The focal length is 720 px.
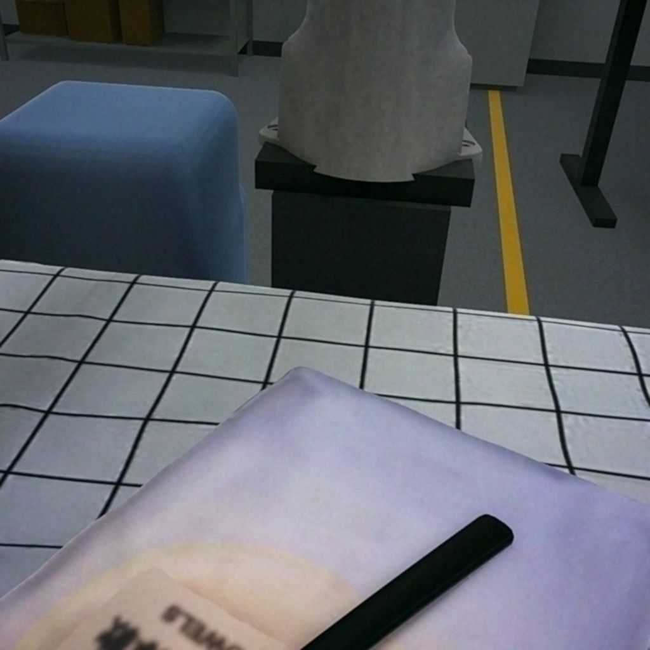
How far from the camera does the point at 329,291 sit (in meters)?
0.605

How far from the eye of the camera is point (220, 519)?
0.506 feet

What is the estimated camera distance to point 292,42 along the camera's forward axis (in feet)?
1.813

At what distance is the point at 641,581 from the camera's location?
0.509 feet

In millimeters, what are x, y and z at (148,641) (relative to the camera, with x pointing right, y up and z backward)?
(-31, -57, -129)

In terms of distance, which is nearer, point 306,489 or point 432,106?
point 306,489

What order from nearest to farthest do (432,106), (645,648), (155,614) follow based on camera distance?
(155,614) → (645,648) → (432,106)

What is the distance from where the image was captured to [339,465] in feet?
0.558

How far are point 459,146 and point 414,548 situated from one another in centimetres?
47.7

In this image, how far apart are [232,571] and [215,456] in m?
0.036

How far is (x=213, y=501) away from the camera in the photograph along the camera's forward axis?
159mm

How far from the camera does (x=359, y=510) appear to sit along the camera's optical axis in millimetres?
157

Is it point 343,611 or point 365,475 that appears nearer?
point 343,611

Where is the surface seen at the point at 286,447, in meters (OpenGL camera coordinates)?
(-0.009, -0.030, -0.175)

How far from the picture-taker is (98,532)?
6.04 inches

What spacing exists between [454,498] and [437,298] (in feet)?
1.455

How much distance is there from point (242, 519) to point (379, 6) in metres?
0.433

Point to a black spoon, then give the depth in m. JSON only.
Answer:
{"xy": [451, 568], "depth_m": 0.139}
